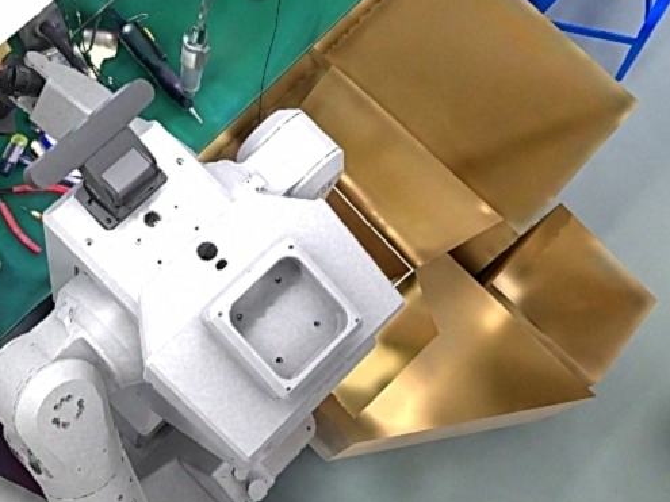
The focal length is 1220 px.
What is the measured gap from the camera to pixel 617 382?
10.331 feet

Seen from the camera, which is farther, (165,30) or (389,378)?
(389,378)

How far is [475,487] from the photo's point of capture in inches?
118.24

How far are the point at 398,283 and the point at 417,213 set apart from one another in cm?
16.2

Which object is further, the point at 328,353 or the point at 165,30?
the point at 165,30

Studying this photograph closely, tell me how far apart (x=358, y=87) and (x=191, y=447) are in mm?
815

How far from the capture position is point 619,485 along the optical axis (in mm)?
3074

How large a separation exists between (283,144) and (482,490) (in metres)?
1.669

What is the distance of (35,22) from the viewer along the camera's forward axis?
2186 mm

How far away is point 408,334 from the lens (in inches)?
97.95

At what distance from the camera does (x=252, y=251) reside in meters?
1.359

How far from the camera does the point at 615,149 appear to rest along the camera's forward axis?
3.333 meters

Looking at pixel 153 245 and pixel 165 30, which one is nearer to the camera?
pixel 153 245

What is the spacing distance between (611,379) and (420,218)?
0.927 meters

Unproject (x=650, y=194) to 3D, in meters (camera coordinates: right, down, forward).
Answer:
(0.844, -0.153, 3.315)

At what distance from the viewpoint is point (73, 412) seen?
4.741 feet

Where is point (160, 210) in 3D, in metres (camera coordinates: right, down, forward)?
(-0.206, -0.048, 1.436)

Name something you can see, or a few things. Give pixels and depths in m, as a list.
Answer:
- hanging power screwdriver (190, 50): 2.005 m
